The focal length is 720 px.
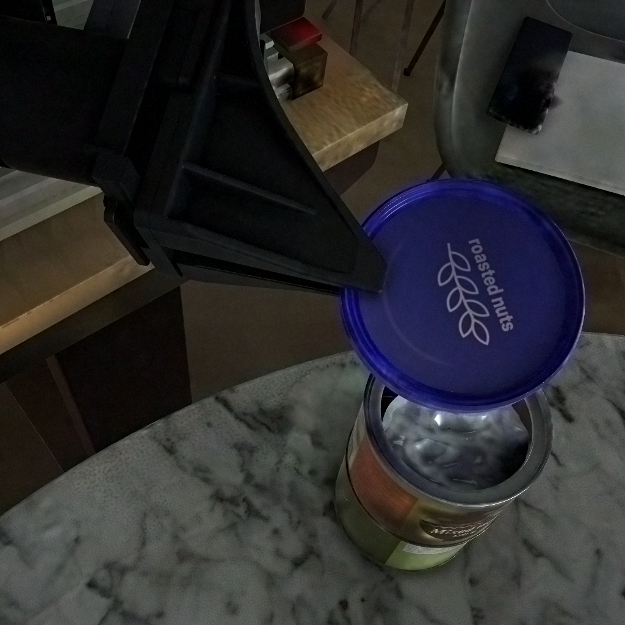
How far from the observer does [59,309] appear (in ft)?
1.73

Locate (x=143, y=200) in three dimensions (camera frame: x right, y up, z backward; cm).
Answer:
(-5.6, 3.7, -23.5)

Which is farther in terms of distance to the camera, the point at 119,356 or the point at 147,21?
the point at 119,356

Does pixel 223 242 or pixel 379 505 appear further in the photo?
pixel 379 505

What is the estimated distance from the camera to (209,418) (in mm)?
441

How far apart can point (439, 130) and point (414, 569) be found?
0.65 meters

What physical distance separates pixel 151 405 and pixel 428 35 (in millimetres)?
1231

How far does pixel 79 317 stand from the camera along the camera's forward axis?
0.57 m

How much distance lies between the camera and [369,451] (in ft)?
1.03

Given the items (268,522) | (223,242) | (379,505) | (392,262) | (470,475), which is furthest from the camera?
(268,522)

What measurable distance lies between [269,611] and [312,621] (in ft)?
0.08

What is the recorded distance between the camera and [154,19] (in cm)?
24.4

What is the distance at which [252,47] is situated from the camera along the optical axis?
9.92 inches

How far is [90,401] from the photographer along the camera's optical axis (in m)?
0.72

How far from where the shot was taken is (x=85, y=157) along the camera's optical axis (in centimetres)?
25.7

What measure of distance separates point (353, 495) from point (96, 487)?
0.495 ft

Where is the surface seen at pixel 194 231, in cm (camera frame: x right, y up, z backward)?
(-3.9, 2.6, -23.4)
